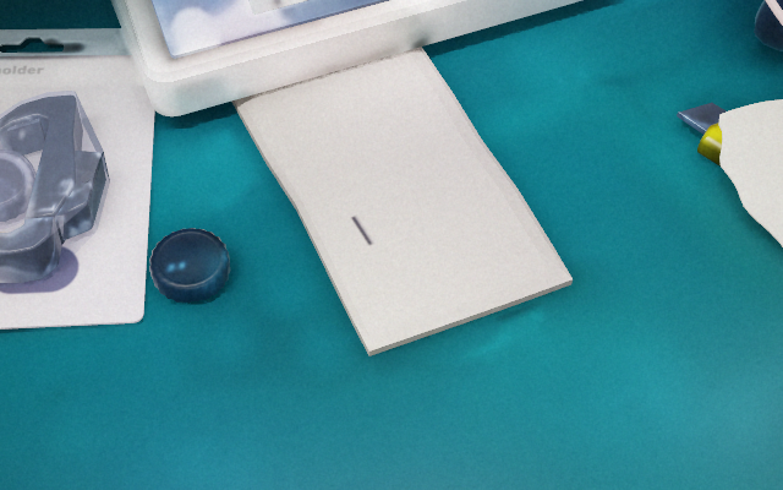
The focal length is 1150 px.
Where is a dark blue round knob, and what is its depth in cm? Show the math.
Location: (187, 275)
Edge pixels: (150, 265), (229, 265)
Apparent size = 229 - 150 = 79 px
Actual size ~ 3.2 cm
Depth = focal length * actual size / apparent size = 1150 * 3.2 / 79 = 46.6 cm
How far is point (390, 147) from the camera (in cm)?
51.0
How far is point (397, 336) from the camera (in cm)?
45.7
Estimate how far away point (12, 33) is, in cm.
54.8
